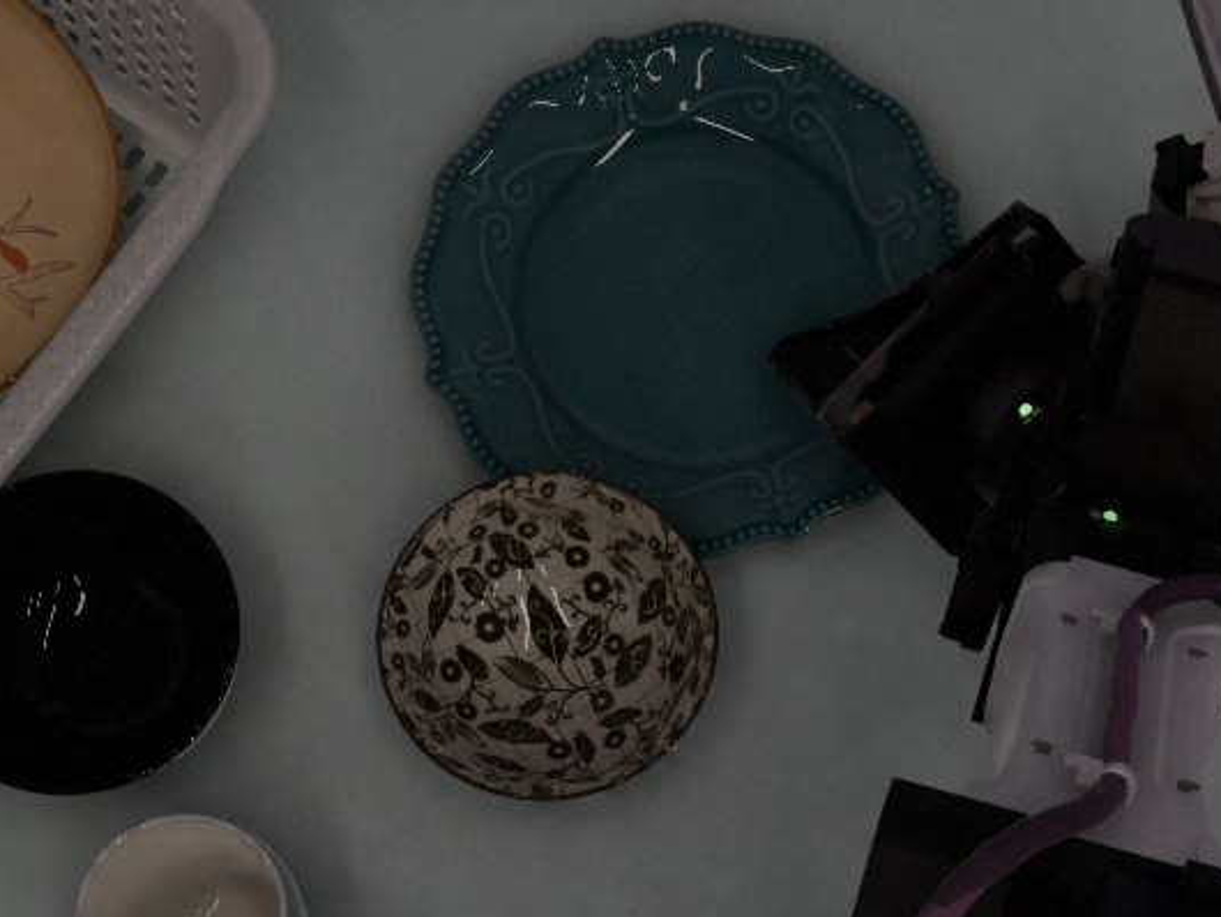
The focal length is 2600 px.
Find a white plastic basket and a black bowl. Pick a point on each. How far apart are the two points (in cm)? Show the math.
White plastic basket: pixel (199, 173), depth ~ 87.4 cm
Black bowl: pixel (120, 593), depth ~ 94.7 cm
Difference across the image ~ 14.6 cm
Depth difference = 94.7 - 87.4 = 7.3 cm
Distance = sqrt(difference across the image**2 + depth difference**2) = sqrt(14.6**2 + 7.3**2) = 16.3 cm
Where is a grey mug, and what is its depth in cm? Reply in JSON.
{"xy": [185, 899], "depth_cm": 92.7}
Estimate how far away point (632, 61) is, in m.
0.975
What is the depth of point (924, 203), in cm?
97.5
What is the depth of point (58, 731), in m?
0.934
